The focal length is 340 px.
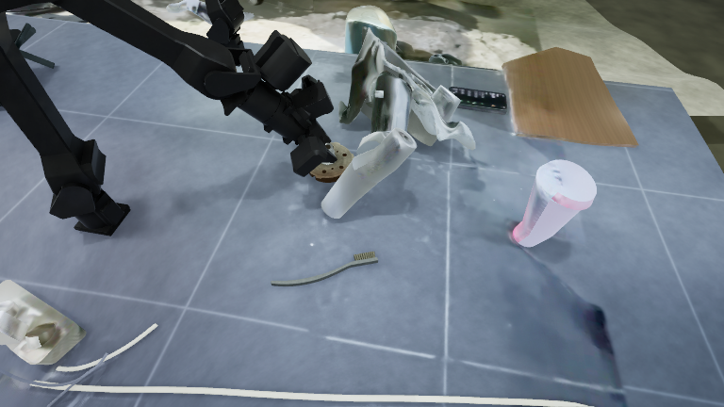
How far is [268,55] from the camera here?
0.485 meters

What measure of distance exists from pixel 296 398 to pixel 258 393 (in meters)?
0.049

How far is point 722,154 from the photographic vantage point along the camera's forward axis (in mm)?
1084

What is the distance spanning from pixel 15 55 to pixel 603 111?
1.084 metres

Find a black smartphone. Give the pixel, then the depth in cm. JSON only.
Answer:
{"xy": [490, 105], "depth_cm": 83.3}

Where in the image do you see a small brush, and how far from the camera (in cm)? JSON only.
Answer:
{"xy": [364, 257], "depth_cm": 56.5}

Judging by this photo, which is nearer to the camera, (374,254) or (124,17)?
(124,17)

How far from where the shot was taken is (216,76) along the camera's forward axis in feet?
1.485

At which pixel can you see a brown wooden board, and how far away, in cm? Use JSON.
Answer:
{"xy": [581, 104], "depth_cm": 84.8}

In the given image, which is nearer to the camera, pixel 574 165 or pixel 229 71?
pixel 229 71

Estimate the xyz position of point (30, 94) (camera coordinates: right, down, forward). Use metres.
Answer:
(-0.397, -0.131, 0.408)

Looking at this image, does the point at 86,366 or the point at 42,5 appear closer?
the point at 86,366

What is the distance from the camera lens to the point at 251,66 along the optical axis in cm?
48.0

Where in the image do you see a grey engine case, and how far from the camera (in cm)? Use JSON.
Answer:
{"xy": [402, 98], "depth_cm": 61.3}

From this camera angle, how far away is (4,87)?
39.2 cm

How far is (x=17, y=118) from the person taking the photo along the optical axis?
0.421m

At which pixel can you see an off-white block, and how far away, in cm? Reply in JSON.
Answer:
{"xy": [47, 328], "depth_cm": 45.5}

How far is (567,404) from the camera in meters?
0.440

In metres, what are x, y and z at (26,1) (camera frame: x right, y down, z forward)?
(-0.335, -0.202, 0.340)

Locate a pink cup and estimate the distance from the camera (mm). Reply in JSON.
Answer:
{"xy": [541, 221], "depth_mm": 521}

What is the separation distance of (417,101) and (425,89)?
30mm

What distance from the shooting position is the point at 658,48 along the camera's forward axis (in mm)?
1504

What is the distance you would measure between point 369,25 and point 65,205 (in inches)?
33.60
